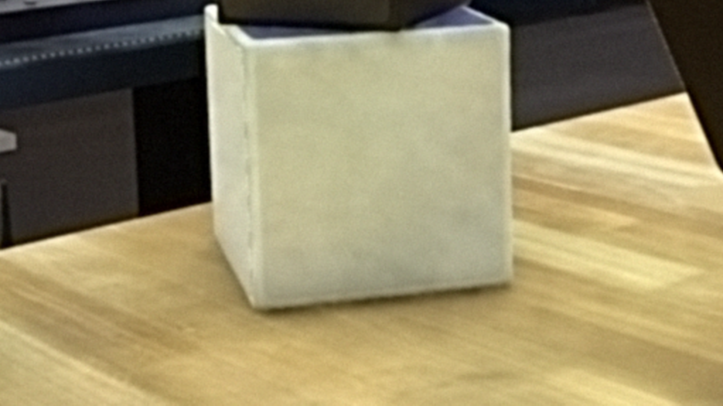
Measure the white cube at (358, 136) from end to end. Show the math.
True size ≈ 7.1 cm
Opposite edges: (357, 31), (361, 299)
Size in the image = √((361 - 357)² + (299 - 31)²) = 268 px
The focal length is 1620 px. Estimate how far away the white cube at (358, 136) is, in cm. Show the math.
Depth = focal length × true size / size in the image = 1620 × 7.1 / 268 = 42.9 cm
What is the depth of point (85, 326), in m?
0.413
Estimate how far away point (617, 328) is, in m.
0.400
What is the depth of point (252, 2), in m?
0.430
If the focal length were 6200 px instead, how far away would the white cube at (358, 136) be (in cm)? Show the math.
Depth = focal length × true size / size in the image = 6200 × 7.1 / 268 = 164.3 cm
